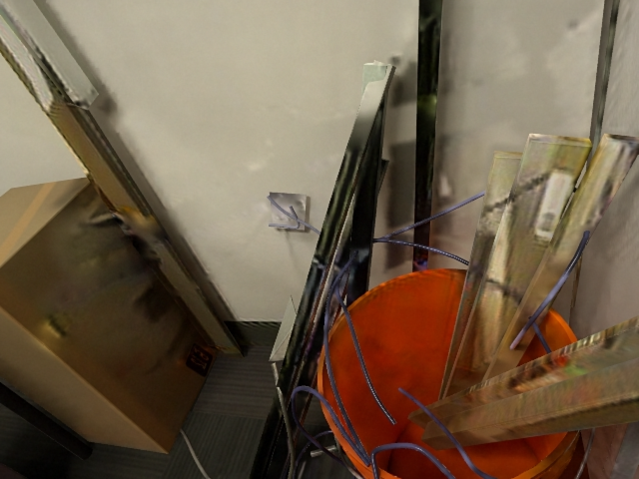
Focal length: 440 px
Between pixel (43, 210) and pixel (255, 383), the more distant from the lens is pixel (255, 383).
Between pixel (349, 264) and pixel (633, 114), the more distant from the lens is pixel (349, 264).
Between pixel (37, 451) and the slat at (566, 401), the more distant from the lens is pixel (37, 451).
